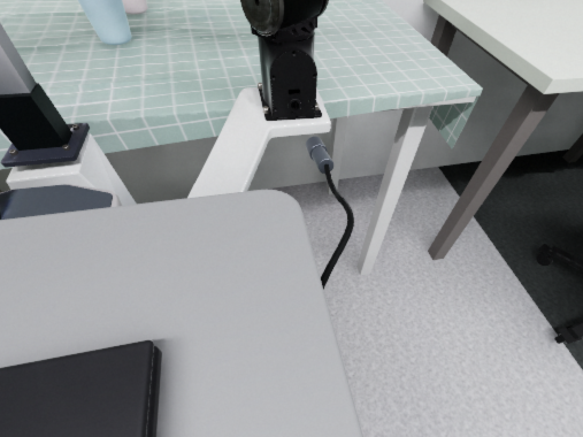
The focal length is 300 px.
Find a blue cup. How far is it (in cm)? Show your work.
Position in the image: (112, 12)
Edge pixels: (87, 17), (124, 7)
Span in pixels = √((124 - 87)² + (17 - 7)²) = 38 px
Real span ≈ 6.7 cm
Depth = focal length · real span / span in pixels = 300 · 6.7 / 38 = 52.9 cm
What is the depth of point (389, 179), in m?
0.782
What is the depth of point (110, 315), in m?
0.183
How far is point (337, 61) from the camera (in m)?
0.596
